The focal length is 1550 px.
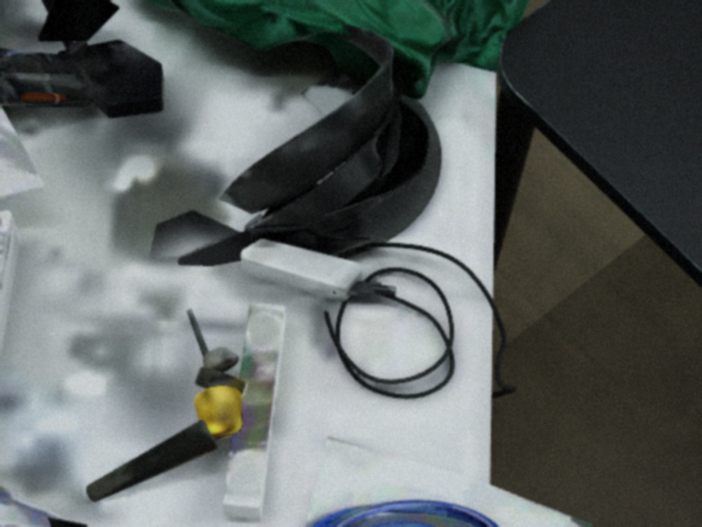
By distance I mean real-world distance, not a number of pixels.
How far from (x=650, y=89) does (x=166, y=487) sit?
52.4 cm

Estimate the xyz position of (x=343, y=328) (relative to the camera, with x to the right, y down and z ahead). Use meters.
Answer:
(-0.006, 0.052, 1.236)

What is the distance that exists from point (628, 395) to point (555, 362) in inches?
4.03

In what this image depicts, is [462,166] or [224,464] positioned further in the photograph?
[462,166]

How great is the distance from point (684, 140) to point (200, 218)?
0.407 meters

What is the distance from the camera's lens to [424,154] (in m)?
1.275

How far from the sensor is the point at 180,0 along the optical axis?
4.221ft

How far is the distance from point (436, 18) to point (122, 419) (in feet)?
1.345

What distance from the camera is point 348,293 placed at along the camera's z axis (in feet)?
4.041

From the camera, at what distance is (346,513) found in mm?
1157

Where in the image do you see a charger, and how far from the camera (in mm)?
(262, 254), 1233 mm

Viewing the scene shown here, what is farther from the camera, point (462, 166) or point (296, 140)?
point (462, 166)

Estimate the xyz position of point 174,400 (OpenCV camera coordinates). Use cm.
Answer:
(-13.7, 10.6, 120.6)

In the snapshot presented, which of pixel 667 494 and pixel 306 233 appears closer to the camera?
pixel 306 233

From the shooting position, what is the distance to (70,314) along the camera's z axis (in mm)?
1237

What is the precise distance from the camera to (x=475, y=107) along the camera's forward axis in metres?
1.333

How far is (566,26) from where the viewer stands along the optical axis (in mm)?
1343

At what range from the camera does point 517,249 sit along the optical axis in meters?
2.102
